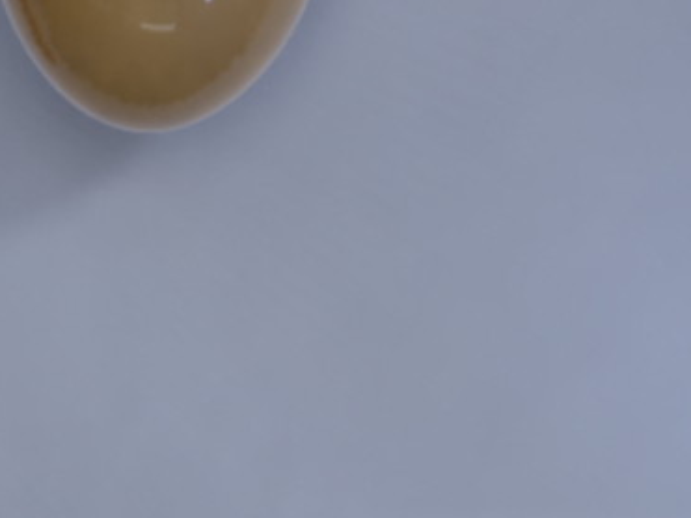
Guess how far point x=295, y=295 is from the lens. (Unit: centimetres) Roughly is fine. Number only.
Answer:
24
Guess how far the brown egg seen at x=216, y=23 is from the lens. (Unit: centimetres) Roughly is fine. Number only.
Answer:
17
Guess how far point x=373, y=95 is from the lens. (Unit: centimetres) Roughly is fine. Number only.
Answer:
22
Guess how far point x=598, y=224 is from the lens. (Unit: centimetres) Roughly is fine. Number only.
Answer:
23
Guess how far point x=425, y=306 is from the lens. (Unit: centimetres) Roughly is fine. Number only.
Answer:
24
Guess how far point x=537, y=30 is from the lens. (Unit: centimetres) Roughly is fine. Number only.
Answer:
22
